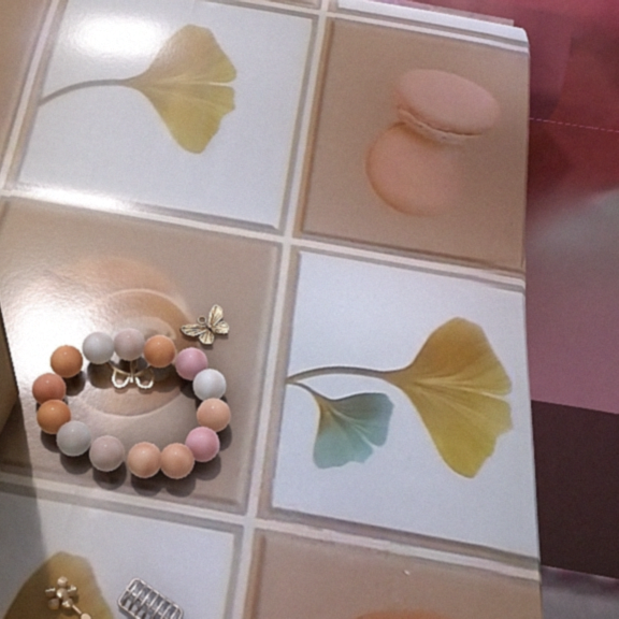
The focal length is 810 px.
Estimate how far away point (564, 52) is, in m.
0.339
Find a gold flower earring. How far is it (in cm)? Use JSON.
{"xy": [52, 590], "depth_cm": 21.1}
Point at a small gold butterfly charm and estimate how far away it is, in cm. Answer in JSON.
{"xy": [207, 341], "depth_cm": 25.8}
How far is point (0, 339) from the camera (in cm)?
21.2
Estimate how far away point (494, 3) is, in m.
0.341
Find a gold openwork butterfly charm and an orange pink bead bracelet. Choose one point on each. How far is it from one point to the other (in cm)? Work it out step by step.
Gold openwork butterfly charm: at (133, 375), depth ≈ 24.9 cm
Orange pink bead bracelet: at (190, 366), depth ≈ 24.4 cm
Gap across the image ≈ 1.8 cm
Depth gap = 24.9 - 24.4 = 0.5 cm
Straight-line distance = √(gap across the image² + depth gap²) = √(1.8² + 0.5²) = 1.9 cm
